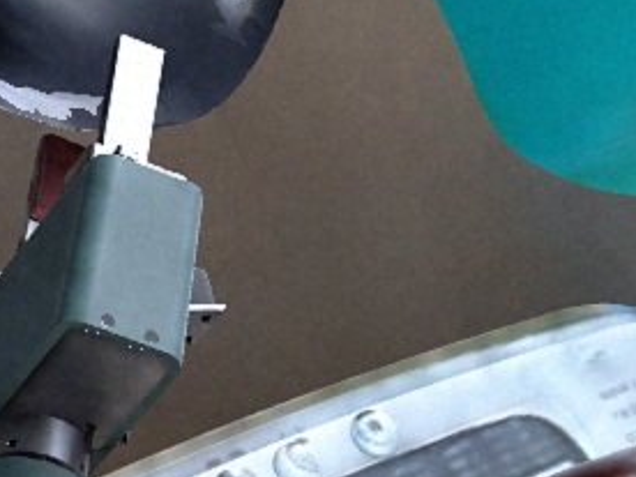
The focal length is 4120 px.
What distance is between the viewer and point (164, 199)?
1.414m

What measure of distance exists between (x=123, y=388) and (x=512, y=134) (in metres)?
0.350

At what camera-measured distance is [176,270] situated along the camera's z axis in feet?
4.592

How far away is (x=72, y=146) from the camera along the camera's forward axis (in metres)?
1.547

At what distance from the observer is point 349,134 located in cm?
201.8

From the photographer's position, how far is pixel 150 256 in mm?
1398

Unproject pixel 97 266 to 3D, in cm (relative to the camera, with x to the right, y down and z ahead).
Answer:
(-7.4, 0.9, 138.5)

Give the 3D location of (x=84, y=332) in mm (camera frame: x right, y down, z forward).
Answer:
(-78, 32, 1375)

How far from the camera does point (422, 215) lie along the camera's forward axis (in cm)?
198.7

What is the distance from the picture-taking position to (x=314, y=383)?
2092 mm

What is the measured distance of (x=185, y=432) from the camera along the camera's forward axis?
219.7cm

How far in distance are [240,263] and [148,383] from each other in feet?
2.376

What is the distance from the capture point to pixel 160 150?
215.3 cm

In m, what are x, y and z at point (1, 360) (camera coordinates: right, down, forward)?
(-0.110, 0.042, 1.428)

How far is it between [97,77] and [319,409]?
0.229 metres
